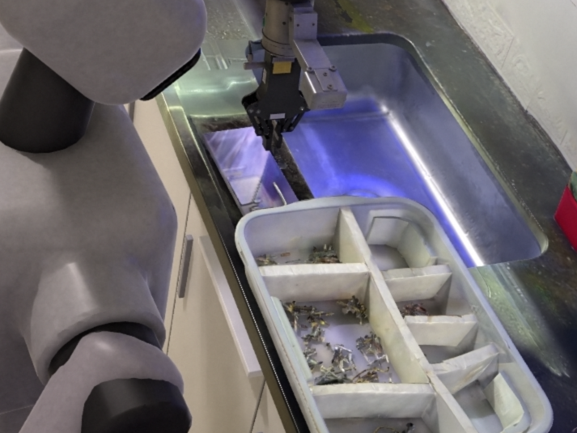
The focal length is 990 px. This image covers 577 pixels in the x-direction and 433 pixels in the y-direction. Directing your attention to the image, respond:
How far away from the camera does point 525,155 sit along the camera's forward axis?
4.878ft

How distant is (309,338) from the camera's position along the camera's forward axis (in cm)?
113.6

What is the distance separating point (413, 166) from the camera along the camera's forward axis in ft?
5.398

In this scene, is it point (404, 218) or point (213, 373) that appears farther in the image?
point (213, 373)

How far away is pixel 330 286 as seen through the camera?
1173 millimetres

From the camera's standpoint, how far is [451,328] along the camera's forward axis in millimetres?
1160

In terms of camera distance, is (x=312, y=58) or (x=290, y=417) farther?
(x=312, y=58)

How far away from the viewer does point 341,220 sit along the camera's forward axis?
48.44 inches

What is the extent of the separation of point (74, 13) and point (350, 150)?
101.4 centimetres

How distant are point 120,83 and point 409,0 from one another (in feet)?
3.665

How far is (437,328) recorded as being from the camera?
1156 mm

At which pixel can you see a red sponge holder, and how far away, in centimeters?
[576, 233], 134.7 centimeters

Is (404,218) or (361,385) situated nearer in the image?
(361,385)

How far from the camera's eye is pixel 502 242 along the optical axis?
57.73 inches

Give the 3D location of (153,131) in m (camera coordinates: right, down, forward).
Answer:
(-0.217, -0.137, 1.586)

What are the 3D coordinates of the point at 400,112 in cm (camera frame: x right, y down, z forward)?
(19.5, -17.9, 171.2)

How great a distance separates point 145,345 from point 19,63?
243 mm

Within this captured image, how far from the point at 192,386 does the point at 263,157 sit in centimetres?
39.8

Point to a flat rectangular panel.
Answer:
(252, 175)
